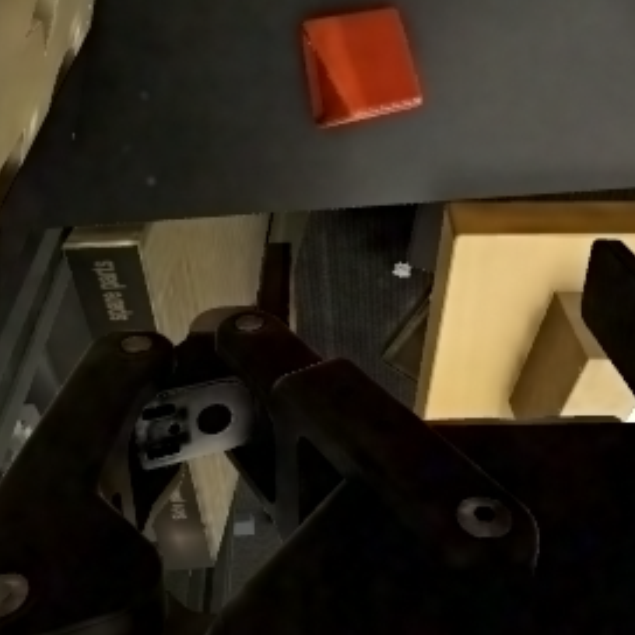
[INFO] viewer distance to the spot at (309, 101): 29.2 cm
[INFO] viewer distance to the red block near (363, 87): 25.2 cm
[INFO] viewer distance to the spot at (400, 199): 33.0 cm
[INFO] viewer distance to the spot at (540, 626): 7.3 cm
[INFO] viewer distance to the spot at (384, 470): 8.3 cm
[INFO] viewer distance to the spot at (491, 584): 7.3 cm
